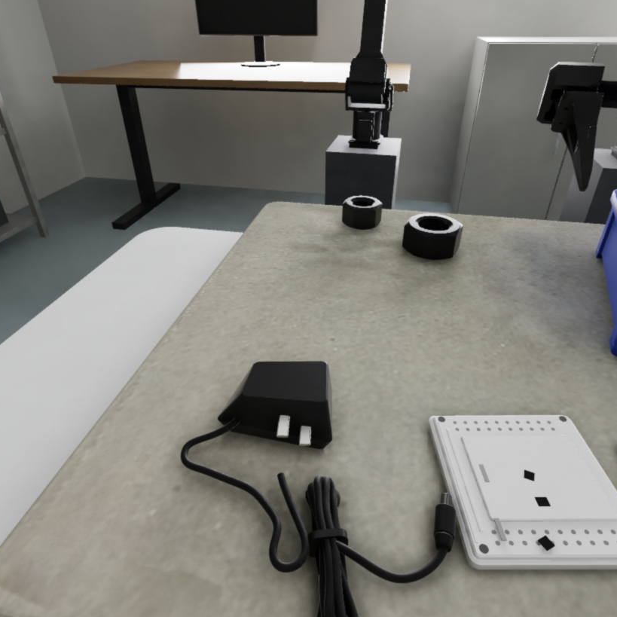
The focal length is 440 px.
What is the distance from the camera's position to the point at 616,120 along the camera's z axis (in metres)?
1.779

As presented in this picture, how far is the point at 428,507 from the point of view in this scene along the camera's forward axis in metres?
0.231

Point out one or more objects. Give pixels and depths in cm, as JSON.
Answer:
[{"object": "white socket panel", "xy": [513, 511], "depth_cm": 21.9}, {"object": "black power adapter", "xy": [282, 397], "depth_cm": 24.9}]

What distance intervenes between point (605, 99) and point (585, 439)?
28.9cm

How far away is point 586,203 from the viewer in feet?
2.705

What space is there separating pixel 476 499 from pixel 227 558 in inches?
4.90

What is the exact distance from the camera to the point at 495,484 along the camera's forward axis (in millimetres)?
231

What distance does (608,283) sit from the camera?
0.390 meters

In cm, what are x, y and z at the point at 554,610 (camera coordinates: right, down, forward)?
(10.4, 12.7, 19.3)

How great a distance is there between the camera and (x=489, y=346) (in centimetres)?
33.5

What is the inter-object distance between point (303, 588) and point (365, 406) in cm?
11.2

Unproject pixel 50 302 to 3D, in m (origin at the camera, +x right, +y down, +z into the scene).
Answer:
(-1.009, -0.026, 1.721)

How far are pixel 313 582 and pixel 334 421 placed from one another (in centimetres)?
9.2

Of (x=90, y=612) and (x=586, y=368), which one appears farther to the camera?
(x=586, y=368)

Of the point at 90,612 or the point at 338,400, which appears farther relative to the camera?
the point at 338,400

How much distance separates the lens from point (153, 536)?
8.63 inches

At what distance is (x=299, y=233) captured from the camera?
502 mm

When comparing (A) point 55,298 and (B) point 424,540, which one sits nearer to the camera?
(B) point 424,540
